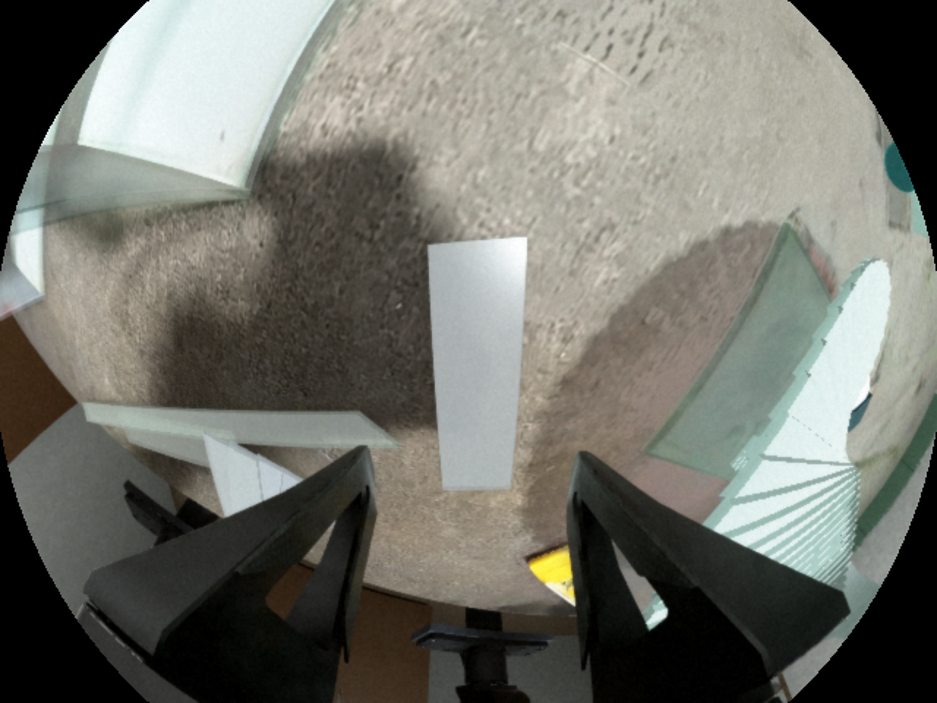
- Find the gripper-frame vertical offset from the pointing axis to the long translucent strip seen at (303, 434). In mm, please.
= 46 down
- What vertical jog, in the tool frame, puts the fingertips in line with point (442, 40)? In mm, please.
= 154 up
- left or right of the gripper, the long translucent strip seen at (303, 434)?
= left
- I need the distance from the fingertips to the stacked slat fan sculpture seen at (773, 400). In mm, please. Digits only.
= 251
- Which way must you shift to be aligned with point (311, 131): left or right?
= left
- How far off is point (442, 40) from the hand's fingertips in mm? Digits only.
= 174
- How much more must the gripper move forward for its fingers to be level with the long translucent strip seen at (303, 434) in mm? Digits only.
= 64
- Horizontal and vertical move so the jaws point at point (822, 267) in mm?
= 265 to the right, 70 up
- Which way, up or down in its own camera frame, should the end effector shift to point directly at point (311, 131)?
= up
